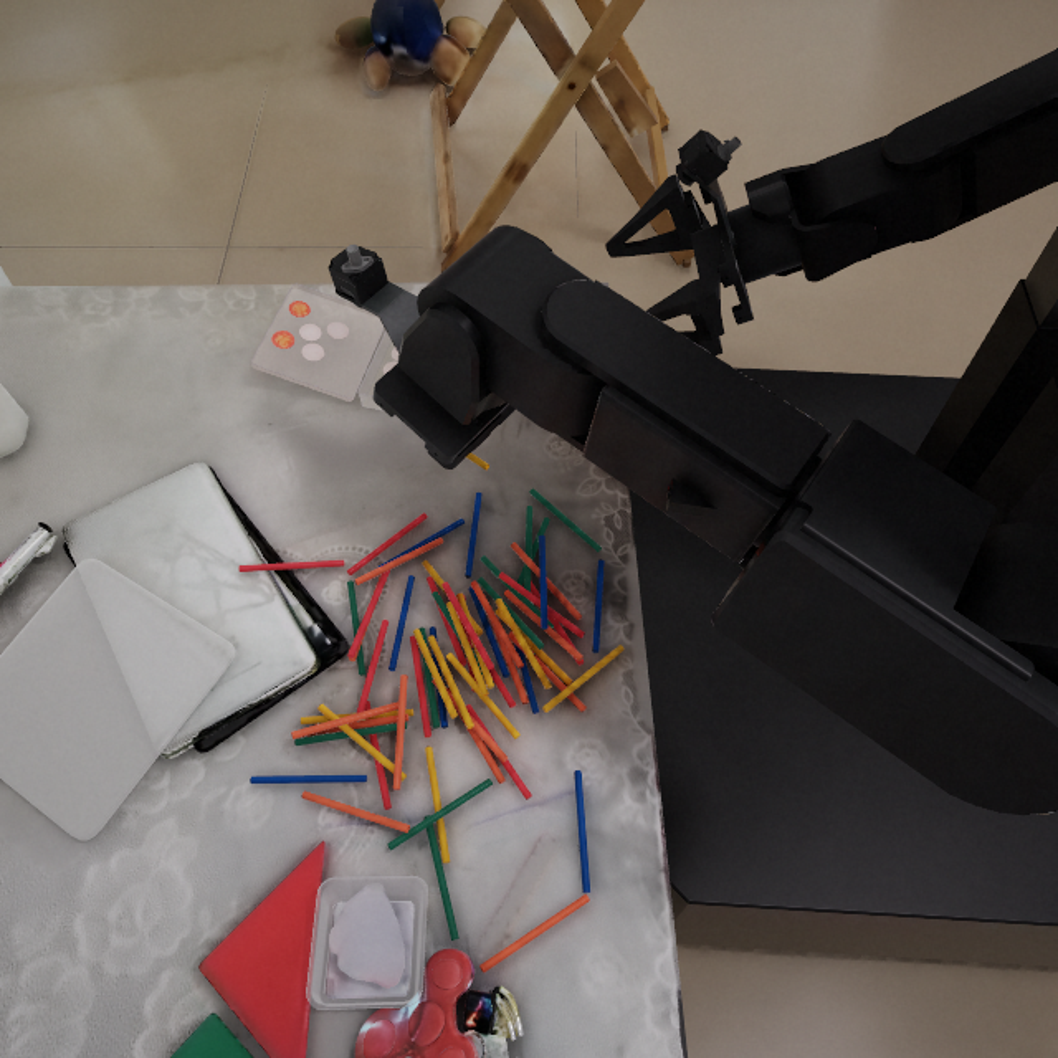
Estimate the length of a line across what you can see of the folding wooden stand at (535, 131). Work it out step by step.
Physical span ≈ 45.6 cm
Endpoints: (433, 139), (669, 122)
Span in the image = √((669 - 433)² + (139 - 122)²) = 237 px
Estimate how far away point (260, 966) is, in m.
0.528
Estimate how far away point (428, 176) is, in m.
1.661
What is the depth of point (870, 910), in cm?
75.4
